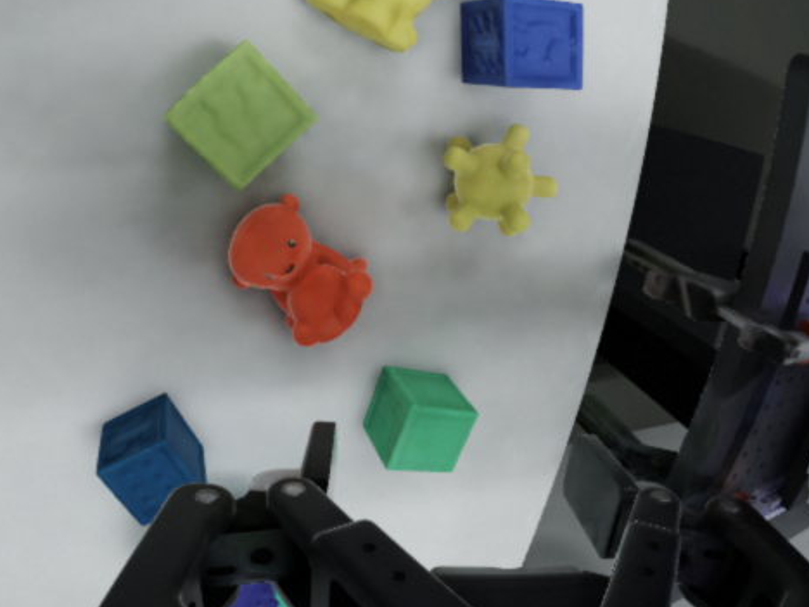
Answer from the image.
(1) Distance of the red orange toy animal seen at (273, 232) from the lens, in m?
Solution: 0.290 metres
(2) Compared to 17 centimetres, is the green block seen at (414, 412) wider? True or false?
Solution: False
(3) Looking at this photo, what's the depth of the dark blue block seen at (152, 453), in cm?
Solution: 31.2 centimetres
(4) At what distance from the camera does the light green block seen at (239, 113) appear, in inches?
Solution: 9.3 inches
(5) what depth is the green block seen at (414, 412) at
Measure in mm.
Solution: 356 millimetres
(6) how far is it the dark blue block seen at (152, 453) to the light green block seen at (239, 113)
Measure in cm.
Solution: 20.1 centimetres
